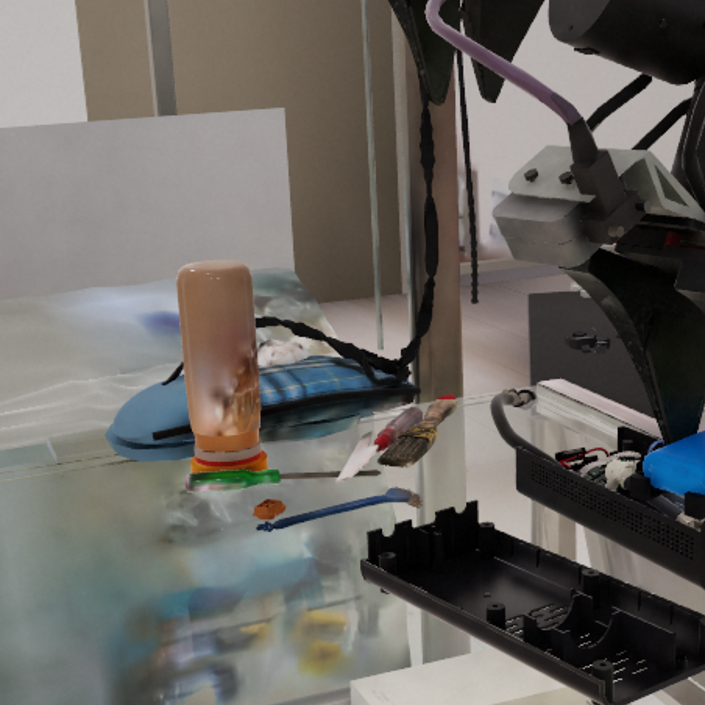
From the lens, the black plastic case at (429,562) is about 27.5 inches away.
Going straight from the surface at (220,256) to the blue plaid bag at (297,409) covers 43.8 inches.
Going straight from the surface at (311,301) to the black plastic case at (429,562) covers 42.0 inches.
